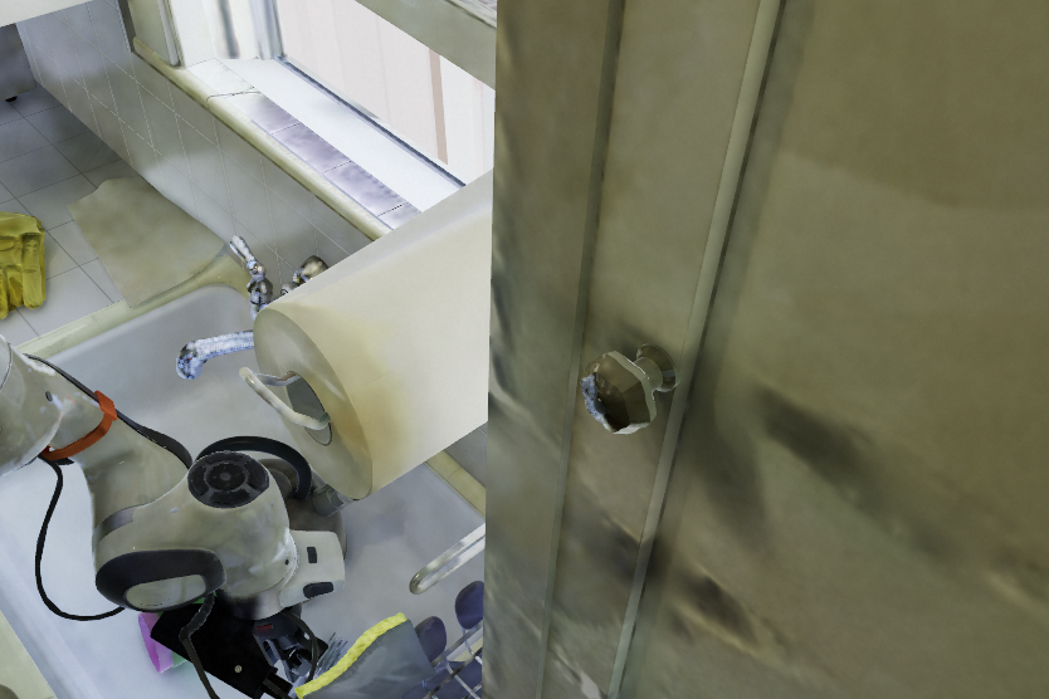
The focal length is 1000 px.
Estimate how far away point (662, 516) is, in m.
0.404
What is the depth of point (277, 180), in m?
1.250
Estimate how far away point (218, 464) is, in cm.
91.6
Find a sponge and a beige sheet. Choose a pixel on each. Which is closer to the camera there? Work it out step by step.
Sponge: pixel (370, 688), depth ~ 86.7 cm
Beige sheet: pixel (138, 243), depth ~ 151.1 cm
Comparison: 86.7 < 151.1
Closer to the camera: sponge
